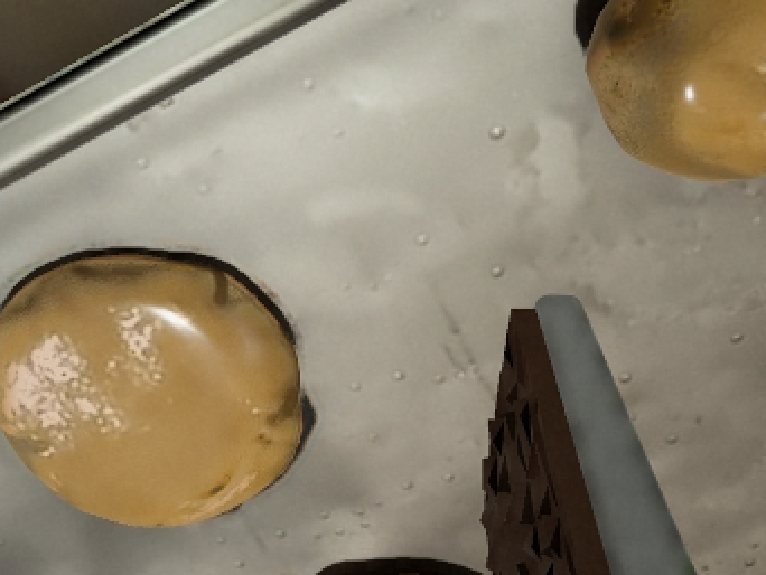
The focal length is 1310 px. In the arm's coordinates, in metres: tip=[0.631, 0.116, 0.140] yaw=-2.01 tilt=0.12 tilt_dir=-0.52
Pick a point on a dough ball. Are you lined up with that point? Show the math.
Dough ball: pixel (708, 1)
Where the gripper would land: (201, 20)
Offset right in the picture ~ 0.077 m
Offset up in the picture ~ 0.010 m
Picture right, in the arm's axes = (cos(yaw), sin(yaw)) = (cos(-2.01), sin(-2.01)) = (-0.425, -0.905)
Picture up, in the arm's axes = (-sin(yaw), cos(yaw)) = (0.905, -0.425)
Move = offset right * picture right + offset up * picture up = 0.077 * (-0.425, -0.905) + 0.010 * (0.905, -0.425) = (-0.024, -0.074) m
Target = tip + move = (0.631, 0.116) + (-0.024, -0.074) = (0.607, 0.042) m
Length of the move = sqrt((-0.024)**2 + (-0.074)**2) = 0.078 m
Lined up (within 0.02 m)? 0.078 >= 0.02, so no
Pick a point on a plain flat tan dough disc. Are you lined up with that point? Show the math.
Plain flat tan dough disc: pixel (171, 352)
Where the gripper would land: (201, 20)
Offset right in the picture ~ -0.006 m
Offset up in the picture ~ -0.064 m
Picture right, in the arm's axes = (cos(yaw), sin(yaw)) = (cos(-2.01), sin(-2.01)) = (-0.425, -0.905)
Picture up, in the arm's axes = (-sin(yaw), cos(yaw)) = (0.905, -0.425)
Move = offset right * picture right + offset up * picture up = -0.006 * (-0.425, -0.905) + (-0.064) * (0.905, -0.425) = (-0.055, 0.033) m
Target = tip + move = (0.631, 0.116) + (-0.055, 0.033) = (0.576, 0.149) m
Length of the move = sqrt((-0.055)**2 + 0.033**2) = 0.064 m
Lined up (within 0.02 m)? 0.064 >= 0.02, so no
